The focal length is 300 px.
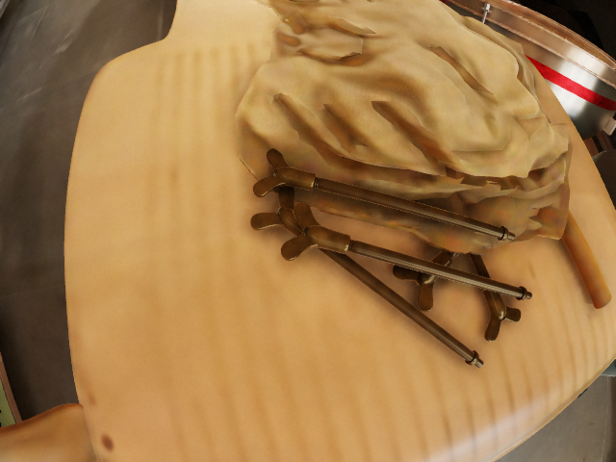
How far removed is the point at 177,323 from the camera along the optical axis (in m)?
0.139

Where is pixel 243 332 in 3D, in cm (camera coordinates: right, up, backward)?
(-3.3, -5.1, -14.4)

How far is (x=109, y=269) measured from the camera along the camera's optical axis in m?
0.135

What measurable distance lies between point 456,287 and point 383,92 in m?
0.116

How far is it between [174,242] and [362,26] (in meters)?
0.183

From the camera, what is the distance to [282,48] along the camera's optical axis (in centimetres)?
19.2

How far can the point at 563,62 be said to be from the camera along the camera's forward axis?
0.997 feet

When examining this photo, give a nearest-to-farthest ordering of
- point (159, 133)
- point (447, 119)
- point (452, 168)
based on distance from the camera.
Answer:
point (447, 119) → point (452, 168) → point (159, 133)

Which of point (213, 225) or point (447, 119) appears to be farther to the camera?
point (213, 225)

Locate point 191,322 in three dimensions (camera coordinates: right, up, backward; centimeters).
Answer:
(-5.9, -4.6, -14.0)

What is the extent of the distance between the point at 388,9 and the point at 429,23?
3.3cm

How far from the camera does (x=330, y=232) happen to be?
144 mm

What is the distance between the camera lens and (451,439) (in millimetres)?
134

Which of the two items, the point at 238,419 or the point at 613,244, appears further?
the point at 613,244

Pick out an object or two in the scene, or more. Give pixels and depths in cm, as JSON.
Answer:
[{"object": "dark tension rod", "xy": [440, 333], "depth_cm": 14.4}, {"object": "dark metal fastener", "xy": [287, 194], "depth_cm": 16.1}, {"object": "orange-brown stick", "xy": [587, 269], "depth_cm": 14.9}]

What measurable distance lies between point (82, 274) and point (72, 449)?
0.097 metres

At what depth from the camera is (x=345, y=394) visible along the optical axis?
14.0 centimetres

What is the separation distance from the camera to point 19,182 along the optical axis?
51.9cm
